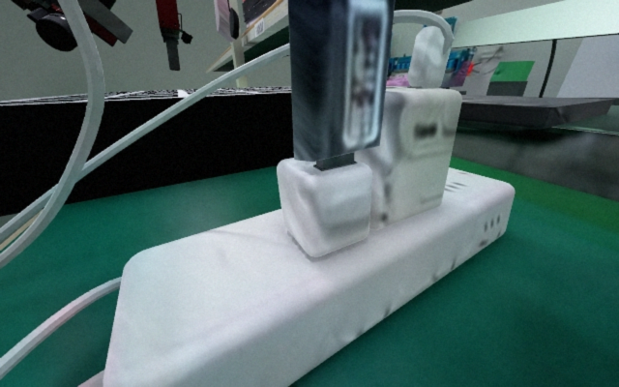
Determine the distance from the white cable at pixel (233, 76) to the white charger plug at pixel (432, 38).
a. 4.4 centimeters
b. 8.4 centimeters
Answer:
b
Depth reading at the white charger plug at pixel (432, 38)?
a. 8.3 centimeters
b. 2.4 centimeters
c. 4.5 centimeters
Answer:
a
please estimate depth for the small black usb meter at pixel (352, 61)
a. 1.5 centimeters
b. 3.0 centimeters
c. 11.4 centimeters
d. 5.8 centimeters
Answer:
d
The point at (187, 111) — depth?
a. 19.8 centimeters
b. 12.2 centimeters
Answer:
a
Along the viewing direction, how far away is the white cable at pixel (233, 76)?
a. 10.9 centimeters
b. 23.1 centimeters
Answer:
a
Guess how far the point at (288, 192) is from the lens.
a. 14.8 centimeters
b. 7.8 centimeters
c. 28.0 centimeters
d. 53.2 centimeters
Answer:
b
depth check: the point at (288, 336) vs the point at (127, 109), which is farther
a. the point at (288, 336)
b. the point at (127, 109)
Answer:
b
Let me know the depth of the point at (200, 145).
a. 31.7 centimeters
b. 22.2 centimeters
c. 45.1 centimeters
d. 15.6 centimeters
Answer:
b
